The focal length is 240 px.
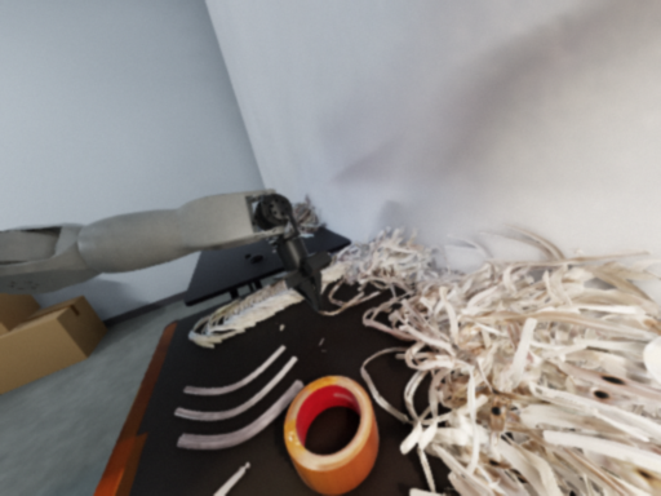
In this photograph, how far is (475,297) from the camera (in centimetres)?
30.8

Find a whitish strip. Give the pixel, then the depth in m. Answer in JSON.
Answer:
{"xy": [378, 399], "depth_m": 0.303}

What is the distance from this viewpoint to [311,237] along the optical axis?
103.6cm

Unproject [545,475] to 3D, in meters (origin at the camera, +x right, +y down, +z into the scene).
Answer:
(0.146, 0.155, 0.160)

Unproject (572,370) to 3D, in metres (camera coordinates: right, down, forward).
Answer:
(0.184, 0.093, 0.179)

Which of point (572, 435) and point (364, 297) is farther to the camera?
point (364, 297)

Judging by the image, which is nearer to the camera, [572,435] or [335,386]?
[572,435]

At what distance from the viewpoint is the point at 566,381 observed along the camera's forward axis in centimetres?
20.2

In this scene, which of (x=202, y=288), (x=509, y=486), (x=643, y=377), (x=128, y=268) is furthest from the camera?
(x=202, y=288)

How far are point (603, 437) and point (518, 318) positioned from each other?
3.93 inches

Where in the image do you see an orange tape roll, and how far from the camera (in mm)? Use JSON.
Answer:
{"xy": [350, 466], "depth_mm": 223}

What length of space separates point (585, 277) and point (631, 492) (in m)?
0.21

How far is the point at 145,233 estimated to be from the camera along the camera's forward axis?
39.8cm

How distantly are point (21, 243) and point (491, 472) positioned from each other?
2.284 ft

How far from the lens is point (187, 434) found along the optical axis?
31.9 centimetres

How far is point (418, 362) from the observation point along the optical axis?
0.29 metres

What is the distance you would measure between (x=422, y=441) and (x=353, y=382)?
0.10 m

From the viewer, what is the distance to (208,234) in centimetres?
41.5

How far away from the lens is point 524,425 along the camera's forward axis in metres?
0.19
